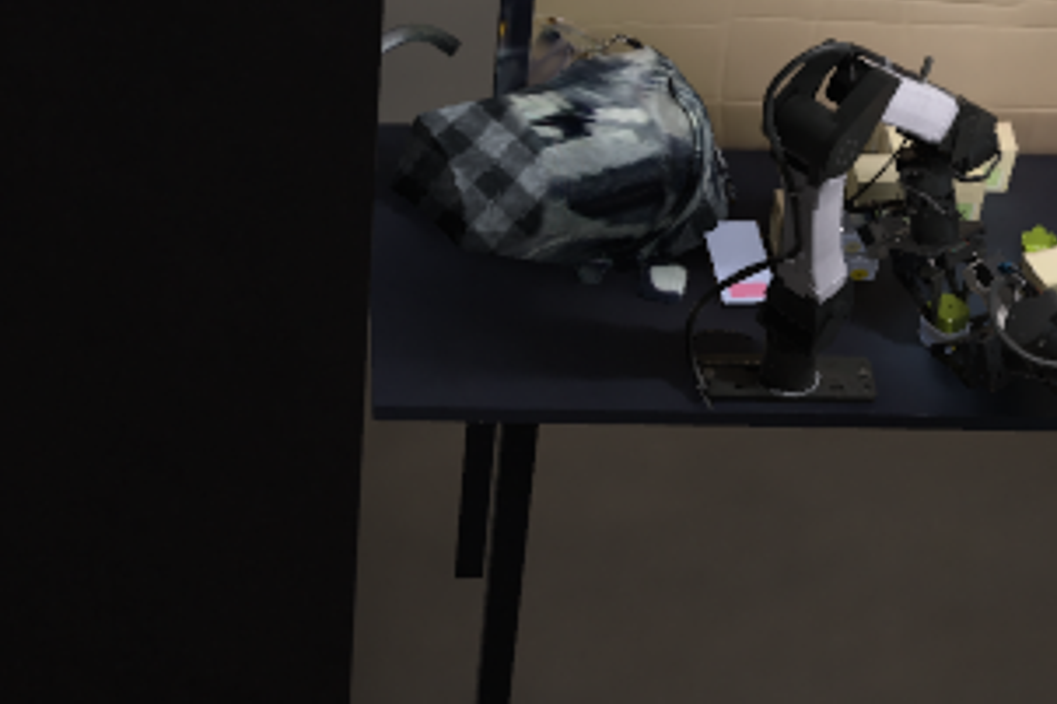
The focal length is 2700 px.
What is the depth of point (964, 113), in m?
2.967
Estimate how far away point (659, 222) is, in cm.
315.1
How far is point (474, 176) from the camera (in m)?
3.201
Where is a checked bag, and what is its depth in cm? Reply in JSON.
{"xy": [596, 187], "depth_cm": 316.4}
